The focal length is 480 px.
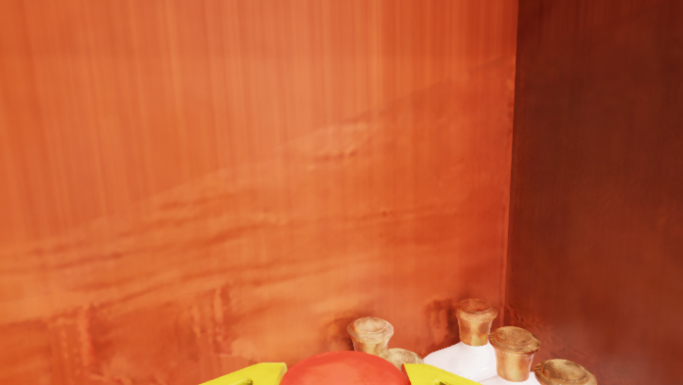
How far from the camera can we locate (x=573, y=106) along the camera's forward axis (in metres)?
0.254

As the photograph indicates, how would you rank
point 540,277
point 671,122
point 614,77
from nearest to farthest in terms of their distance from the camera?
1. point 671,122
2. point 614,77
3. point 540,277

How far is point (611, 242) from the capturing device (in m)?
0.238

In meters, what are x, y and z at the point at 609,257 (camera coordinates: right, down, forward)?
(0.135, 0.033, 0.240)

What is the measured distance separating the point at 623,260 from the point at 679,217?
1.44 inches

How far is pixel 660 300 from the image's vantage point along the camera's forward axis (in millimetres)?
216

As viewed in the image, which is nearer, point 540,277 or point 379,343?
point 379,343

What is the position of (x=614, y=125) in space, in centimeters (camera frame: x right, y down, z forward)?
(13.1, -3.2, 23.1)

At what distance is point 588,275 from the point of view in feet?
0.833

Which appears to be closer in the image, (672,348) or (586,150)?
(672,348)

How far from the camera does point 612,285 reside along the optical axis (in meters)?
0.240

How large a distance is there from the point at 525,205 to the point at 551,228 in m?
0.025

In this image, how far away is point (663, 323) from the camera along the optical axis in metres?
0.215

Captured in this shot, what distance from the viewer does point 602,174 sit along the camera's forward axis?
0.240m

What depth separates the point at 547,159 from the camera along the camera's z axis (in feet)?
0.905

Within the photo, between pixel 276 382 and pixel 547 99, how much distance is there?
24.6 cm

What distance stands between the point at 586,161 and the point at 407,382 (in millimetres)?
210

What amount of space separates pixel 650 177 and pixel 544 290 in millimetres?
99

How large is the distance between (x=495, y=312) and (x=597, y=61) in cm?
15.2

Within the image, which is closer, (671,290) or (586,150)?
(671,290)

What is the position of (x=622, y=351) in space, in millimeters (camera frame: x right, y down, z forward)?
(140, 79, 237)

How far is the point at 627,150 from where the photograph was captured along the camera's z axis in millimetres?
225

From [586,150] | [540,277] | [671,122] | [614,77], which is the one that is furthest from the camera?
[540,277]
